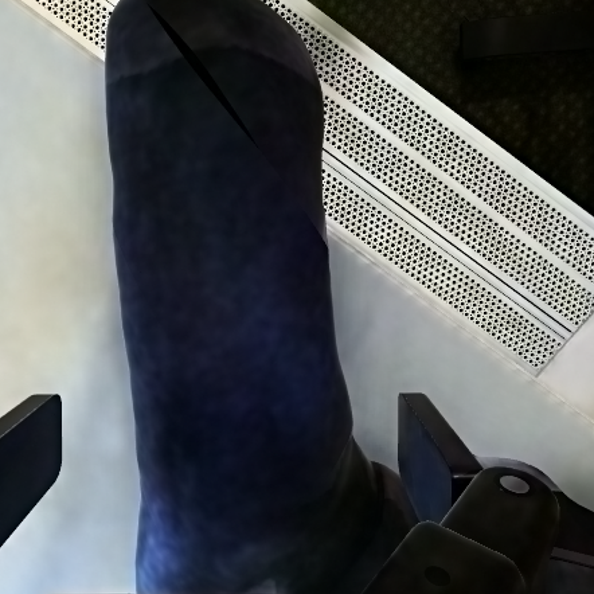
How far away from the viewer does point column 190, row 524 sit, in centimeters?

~12 cm

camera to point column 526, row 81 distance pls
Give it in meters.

~0.83 m

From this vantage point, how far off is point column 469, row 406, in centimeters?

~16 cm

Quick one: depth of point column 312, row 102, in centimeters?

~12 cm

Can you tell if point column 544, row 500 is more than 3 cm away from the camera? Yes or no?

Yes

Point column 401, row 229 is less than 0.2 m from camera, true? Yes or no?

No

